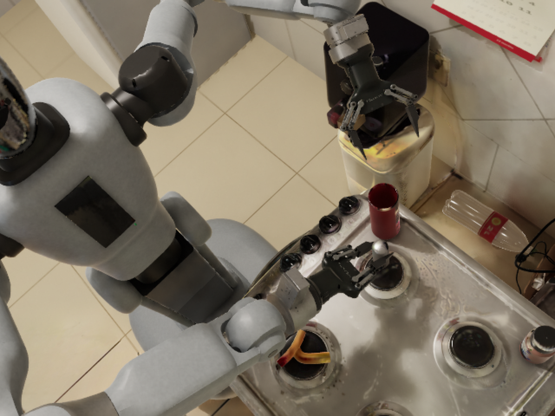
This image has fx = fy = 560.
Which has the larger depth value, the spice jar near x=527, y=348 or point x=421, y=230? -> point x=421, y=230
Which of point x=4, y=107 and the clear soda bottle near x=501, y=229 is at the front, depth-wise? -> point x=4, y=107
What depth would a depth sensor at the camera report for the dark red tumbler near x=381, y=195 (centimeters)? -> 111.2
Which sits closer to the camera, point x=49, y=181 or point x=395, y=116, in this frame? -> point x=49, y=181
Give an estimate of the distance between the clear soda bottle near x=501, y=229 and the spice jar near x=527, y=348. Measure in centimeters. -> 101.0
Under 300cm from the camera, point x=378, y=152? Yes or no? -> Yes
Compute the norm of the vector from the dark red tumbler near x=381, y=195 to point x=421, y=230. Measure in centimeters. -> 12.8
